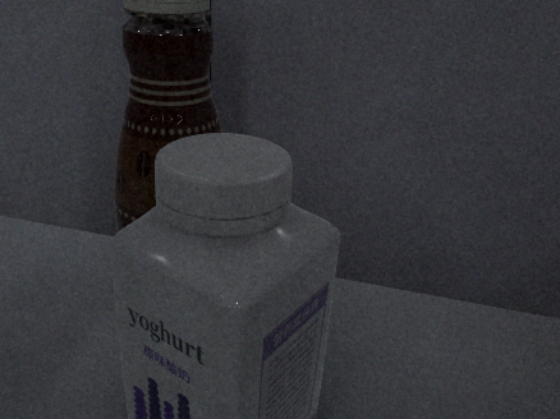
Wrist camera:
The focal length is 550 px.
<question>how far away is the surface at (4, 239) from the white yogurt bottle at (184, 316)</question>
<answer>242 mm</answer>
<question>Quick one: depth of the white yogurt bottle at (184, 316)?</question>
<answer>148 mm</answer>
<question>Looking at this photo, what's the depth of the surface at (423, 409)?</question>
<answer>239 mm</answer>
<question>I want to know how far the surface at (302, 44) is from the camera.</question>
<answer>285 mm</answer>
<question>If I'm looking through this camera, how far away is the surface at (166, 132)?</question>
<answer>232 mm</answer>
